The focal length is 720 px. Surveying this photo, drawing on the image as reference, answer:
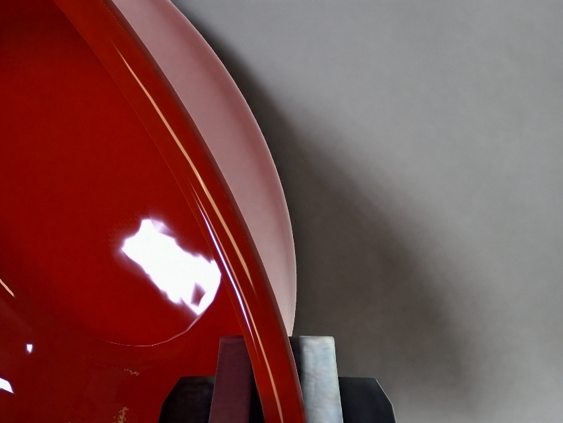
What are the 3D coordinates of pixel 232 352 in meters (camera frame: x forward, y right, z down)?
(0.095, -0.006, 0.019)

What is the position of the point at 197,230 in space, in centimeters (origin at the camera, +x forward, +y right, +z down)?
(14.6, -1.7, 0.4)

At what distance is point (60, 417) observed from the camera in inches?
6.89

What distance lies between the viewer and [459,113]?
11.9 centimetres

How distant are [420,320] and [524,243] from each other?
2.7 centimetres

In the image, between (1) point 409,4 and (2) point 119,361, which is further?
(2) point 119,361

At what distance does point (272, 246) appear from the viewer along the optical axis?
0.10 m

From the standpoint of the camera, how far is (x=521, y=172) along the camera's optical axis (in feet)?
0.39

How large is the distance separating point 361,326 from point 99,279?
6.2 centimetres

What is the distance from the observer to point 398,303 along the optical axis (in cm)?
14.0

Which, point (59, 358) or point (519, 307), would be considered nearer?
point (519, 307)

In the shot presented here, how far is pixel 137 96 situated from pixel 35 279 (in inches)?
4.77

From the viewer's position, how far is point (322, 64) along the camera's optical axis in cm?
12.6

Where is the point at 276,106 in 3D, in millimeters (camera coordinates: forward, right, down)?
(133, -1, -19)

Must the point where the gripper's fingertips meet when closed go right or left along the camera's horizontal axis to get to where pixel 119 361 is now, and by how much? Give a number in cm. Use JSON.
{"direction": "left", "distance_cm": 3.8}

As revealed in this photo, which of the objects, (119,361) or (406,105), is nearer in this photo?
(406,105)

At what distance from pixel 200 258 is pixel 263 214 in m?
0.05

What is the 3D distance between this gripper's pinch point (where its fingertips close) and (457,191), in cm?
4.7

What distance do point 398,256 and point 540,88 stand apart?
0.04m

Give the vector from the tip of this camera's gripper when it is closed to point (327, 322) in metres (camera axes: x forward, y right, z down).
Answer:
(0.044, 0.010, -0.003)

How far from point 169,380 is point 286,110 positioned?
7.0 cm

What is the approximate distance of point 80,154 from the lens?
0.15m

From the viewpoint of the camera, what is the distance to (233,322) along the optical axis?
147 mm

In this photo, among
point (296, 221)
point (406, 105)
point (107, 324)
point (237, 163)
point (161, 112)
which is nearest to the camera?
point (161, 112)

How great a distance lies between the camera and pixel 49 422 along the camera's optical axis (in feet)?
0.57

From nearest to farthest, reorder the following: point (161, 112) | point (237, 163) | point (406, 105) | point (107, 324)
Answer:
point (161, 112), point (237, 163), point (406, 105), point (107, 324)

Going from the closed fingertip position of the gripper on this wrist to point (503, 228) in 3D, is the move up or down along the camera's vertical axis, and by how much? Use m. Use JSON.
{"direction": "up", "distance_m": 0.023}
